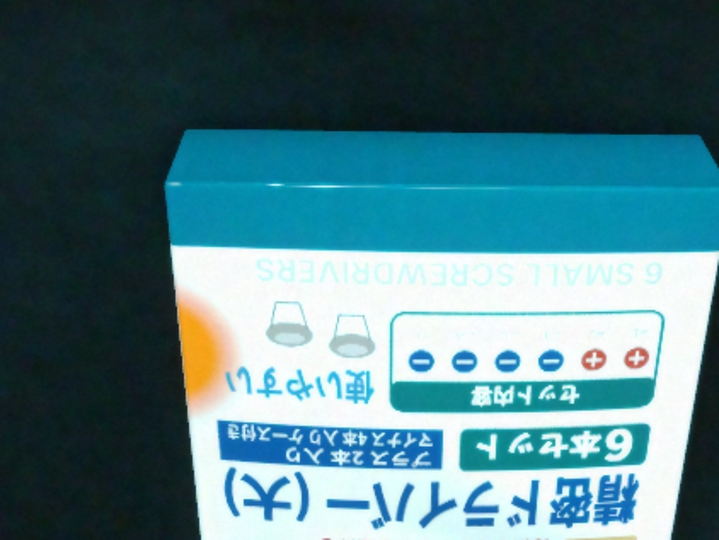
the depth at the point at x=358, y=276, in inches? 6.6in
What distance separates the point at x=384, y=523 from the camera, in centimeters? 18.7cm
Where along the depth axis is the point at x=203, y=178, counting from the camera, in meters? 0.163m
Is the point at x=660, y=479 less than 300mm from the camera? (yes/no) yes
